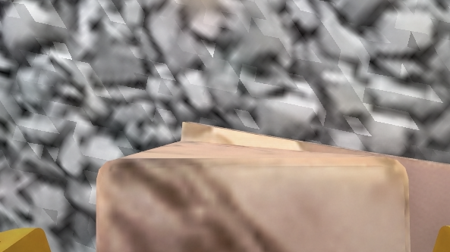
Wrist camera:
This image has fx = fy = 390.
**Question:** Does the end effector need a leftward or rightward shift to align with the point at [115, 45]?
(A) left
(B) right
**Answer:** (A)

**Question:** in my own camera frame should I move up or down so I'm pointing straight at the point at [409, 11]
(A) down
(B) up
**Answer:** (B)

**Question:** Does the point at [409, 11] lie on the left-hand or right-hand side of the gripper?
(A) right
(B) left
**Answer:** (A)

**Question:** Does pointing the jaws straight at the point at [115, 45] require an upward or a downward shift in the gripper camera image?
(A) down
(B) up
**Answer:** (B)

